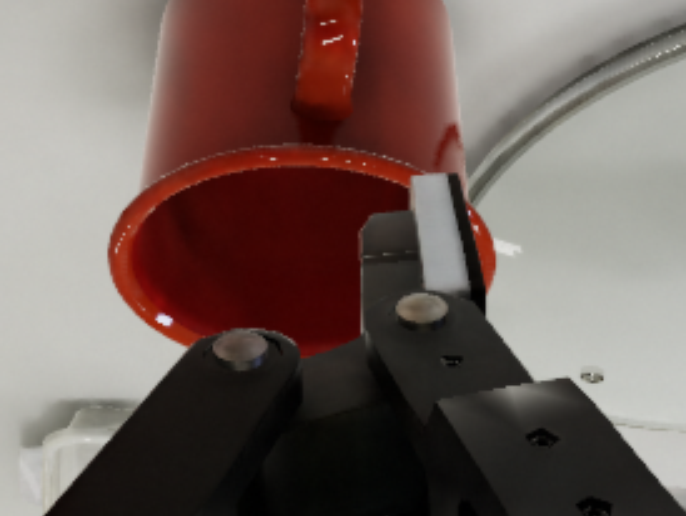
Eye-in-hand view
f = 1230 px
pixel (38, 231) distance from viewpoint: 415 mm
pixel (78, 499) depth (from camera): 100 mm
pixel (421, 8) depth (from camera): 307 mm
